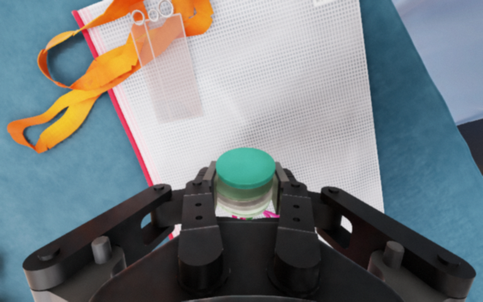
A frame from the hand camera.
Measured along the approach axis, the fingertips are short of the orange neck ribbon at (122,62) by 6.4cm.
Measured left/right from the fingertips, the clear card holder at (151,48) sits 8.3cm to the left.
The lateral offset of the orange neck ribbon at (122,62) from the gripper fingertips is 11.1cm to the left.
In image space, the end effector points at the orange neck ribbon at (122,62) after moving up.
